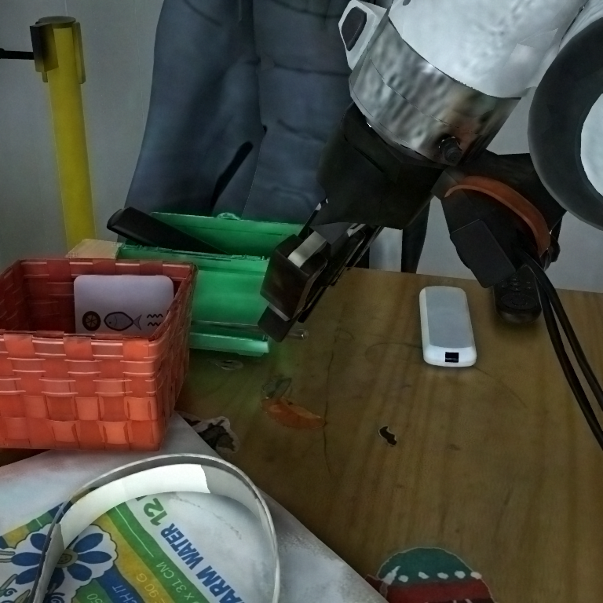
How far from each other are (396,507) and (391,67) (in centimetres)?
25.1

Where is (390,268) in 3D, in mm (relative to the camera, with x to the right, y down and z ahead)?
(106, -39, 1032)

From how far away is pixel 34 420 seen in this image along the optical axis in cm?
52.4

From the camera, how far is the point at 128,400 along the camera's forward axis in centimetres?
51.8

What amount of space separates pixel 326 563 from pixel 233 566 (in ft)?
0.163

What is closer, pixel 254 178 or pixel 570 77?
pixel 570 77

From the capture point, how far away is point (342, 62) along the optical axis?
2.820ft

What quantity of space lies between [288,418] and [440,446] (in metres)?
0.104

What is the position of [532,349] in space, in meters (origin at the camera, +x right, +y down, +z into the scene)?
(0.180, 0.037, 0.673)

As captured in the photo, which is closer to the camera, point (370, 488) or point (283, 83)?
point (370, 488)

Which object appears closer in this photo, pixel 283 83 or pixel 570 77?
pixel 570 77

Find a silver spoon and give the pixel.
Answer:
(244, 328)

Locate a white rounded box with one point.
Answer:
[437, 326]

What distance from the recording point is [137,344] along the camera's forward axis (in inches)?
19.50

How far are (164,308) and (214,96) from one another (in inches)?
16.43

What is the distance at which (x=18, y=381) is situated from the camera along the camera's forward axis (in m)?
0.512

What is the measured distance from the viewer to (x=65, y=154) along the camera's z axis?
1781 millimetres

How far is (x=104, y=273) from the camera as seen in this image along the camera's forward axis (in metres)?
0.613

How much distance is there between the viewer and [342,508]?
509 mm
